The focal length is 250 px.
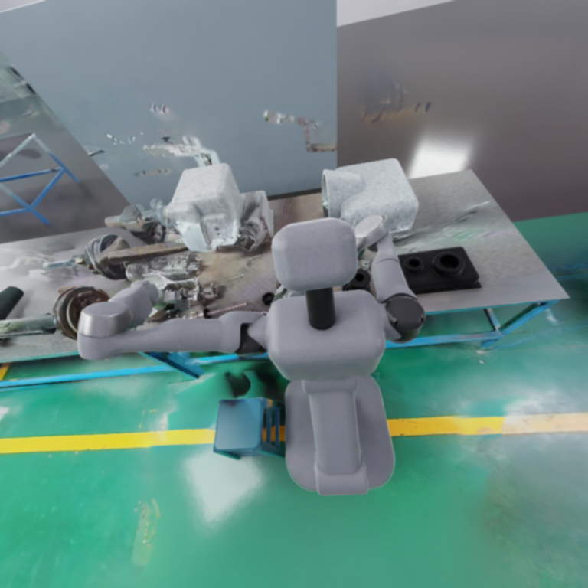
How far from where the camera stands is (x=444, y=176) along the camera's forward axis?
1.59 m

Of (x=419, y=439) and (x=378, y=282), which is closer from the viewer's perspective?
(x=378, y=282)

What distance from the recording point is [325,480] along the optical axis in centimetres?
92.8

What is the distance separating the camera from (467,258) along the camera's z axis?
1154 mm

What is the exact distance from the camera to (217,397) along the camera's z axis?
1772 millimetres

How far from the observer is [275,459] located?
1516 mm

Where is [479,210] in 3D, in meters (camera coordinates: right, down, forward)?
(1.055, -0.472, 1.393)

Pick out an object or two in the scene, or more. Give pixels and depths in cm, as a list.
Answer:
- blue stool [242, 420]: 124.4 cm
- large pale grey block [215, 217]: 119.8 cm

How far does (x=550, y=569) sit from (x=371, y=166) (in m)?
2.13

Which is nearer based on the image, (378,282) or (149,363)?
(378,282)

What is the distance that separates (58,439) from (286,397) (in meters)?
1.75

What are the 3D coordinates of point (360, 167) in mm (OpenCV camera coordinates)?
(382, -722, 1397)

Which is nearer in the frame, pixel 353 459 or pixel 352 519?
pixel 353 459

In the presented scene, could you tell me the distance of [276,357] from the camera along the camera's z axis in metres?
0.61

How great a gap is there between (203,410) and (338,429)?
1213 mm

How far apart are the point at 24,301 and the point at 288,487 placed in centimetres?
200.6

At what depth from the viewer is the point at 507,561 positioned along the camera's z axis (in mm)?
1159

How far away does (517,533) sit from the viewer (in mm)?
1203
